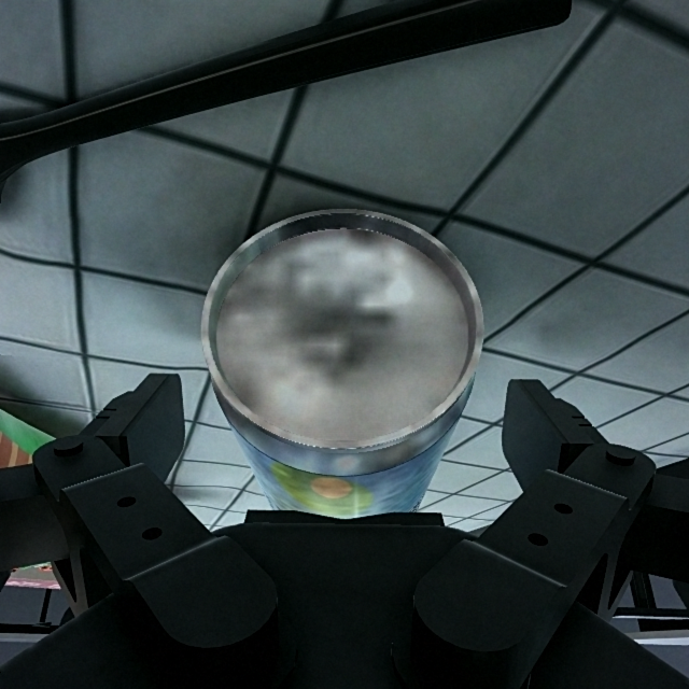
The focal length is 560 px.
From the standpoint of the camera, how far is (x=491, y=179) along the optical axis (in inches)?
4.31

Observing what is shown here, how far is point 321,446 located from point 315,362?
0.058ft

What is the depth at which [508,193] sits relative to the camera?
0.113 m

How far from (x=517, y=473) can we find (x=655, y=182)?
7.1 centimetres

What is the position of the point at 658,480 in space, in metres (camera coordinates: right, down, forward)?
(0.059, 0.026, 0.105)

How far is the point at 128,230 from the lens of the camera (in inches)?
4.80

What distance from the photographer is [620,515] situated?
0.081 meters

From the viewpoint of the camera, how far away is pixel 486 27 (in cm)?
7.8

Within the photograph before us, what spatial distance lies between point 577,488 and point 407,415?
0.094 ft

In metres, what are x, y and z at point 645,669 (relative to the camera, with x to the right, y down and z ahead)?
(0.033, 0.036, 0.061)

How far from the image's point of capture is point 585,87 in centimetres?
9.2

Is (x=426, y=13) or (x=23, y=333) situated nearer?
(x=426, y=13)

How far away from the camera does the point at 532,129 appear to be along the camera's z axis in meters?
0.099

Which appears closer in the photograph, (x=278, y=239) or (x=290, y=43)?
(x=290, y=43)

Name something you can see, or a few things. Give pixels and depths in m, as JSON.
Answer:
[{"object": "black spoon", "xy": [313, 47], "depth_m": 0.081}, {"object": "light blue drink can", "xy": [350, 356], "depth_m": 0.102}]

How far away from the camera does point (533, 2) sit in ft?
0.247

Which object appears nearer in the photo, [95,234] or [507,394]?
[95,234]

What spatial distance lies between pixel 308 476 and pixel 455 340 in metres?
0.037
